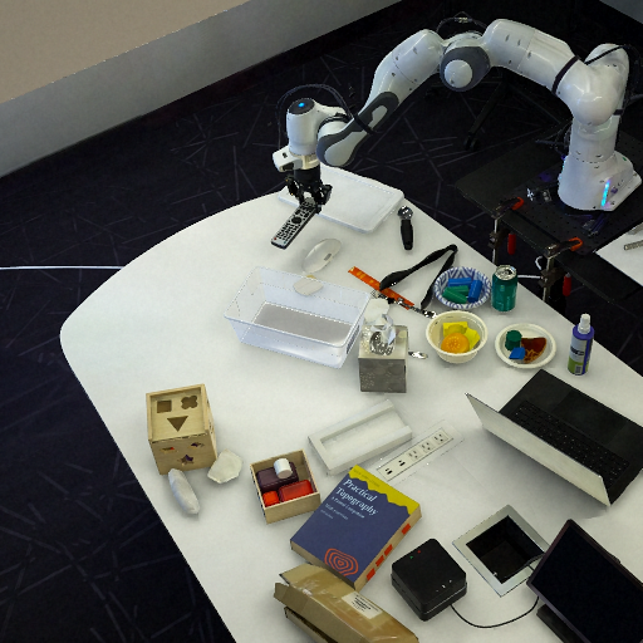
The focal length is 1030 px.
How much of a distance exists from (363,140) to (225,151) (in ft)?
6.494

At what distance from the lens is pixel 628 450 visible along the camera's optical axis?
236.3 cm

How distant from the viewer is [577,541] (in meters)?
2.036

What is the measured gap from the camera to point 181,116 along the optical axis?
15.374 ft

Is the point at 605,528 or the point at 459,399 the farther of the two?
the point at 459,399

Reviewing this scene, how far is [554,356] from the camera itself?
2589 millimetres

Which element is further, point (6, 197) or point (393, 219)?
point (6, 197)

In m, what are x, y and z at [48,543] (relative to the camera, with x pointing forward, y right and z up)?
(3.211, -0.850, -0.689)

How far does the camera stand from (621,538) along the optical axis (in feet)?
7.303

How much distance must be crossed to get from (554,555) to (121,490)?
1680 mm

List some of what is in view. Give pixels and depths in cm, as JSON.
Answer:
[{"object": "brown cardboard box", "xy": [307, 604], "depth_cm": 206.7}, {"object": "patterned bowl", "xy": [443, 279], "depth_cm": 276.5}, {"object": "clear plastic bin", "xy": [303, 319], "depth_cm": 273.8}, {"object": "black box", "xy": [438, 572], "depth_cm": 212.8}, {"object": "grey remote control", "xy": [294, 225], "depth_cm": 286.3}, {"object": "blue textbook", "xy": [353, 546], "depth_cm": 221.4}]

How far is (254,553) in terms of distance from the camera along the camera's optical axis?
7.455ft

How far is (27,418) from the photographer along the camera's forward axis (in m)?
3.561

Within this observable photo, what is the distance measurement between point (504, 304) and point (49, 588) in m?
1.601

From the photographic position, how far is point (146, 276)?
290.5 centimetres

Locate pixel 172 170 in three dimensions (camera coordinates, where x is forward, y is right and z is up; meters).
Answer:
(4.444, -0.641, 0.651)

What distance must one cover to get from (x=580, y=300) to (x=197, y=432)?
1874 millimetres

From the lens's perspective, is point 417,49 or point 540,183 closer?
point 417,49
